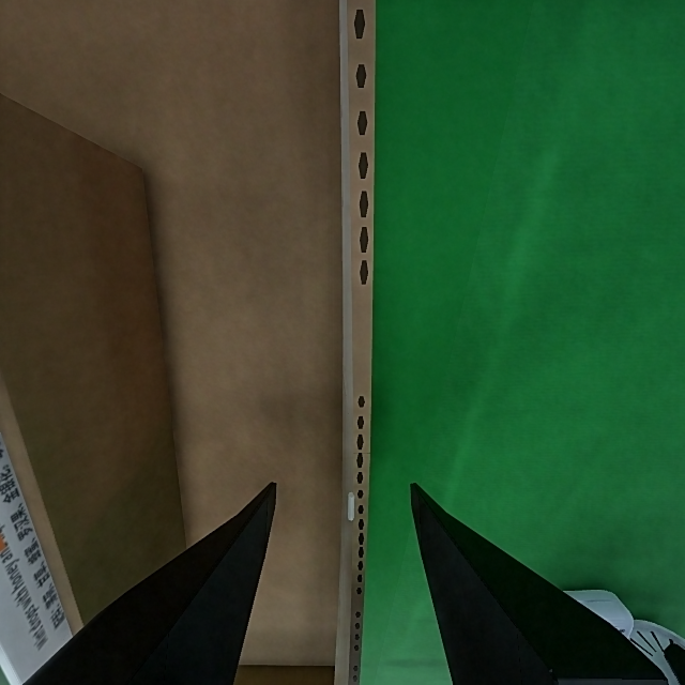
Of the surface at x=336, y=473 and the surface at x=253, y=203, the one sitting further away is the surface at x=336, y=473.
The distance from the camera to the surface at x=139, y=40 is 9 cm.
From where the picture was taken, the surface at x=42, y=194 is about 7 cm away.
